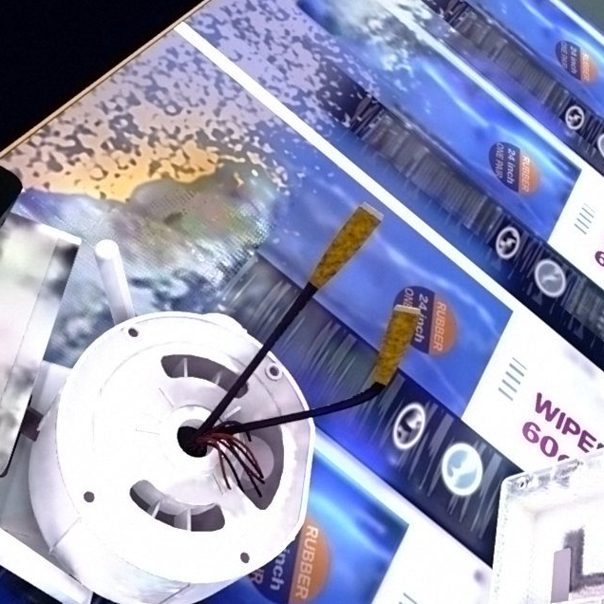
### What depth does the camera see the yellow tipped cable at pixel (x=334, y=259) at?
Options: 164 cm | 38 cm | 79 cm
38 cm

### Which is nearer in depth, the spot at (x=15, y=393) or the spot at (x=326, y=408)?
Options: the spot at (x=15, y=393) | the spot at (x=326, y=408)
the spot at (x=15, y=393)

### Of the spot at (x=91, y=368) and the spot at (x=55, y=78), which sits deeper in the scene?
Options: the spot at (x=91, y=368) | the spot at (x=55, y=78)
the spot at (x=55, y=78)

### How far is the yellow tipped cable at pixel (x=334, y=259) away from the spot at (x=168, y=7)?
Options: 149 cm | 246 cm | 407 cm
149 cm

